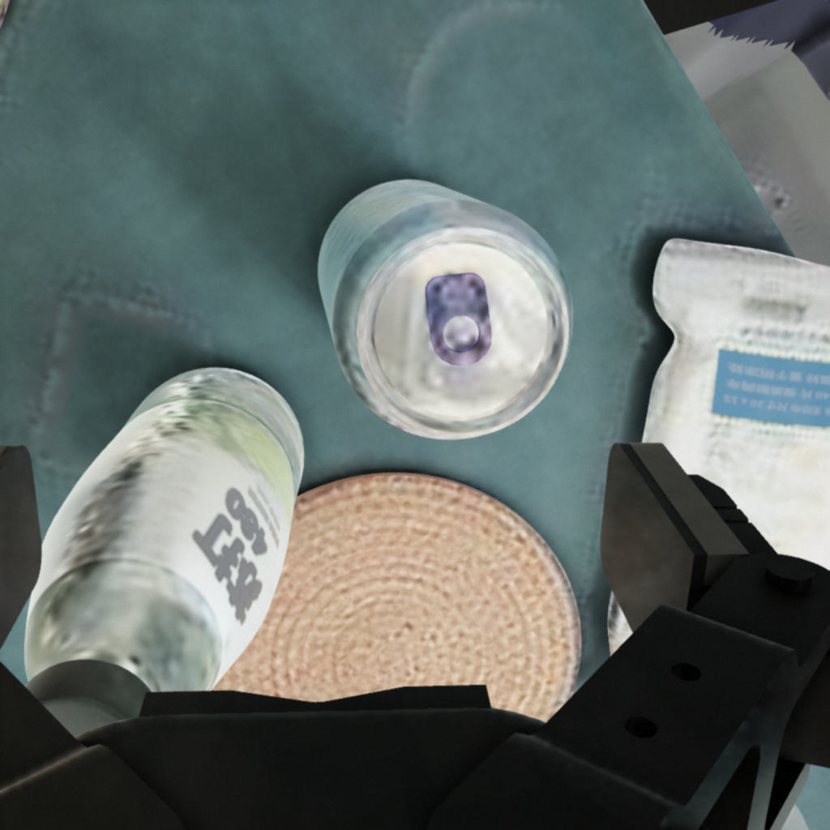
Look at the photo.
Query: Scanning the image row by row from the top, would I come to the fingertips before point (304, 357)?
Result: no
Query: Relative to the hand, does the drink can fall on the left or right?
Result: right
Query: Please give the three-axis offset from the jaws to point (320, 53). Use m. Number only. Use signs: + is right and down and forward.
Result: 0.00, -0.06, 0.23
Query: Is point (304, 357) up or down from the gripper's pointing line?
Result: down
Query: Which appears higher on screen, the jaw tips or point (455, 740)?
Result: the jaw tips
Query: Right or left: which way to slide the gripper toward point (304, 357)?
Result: left
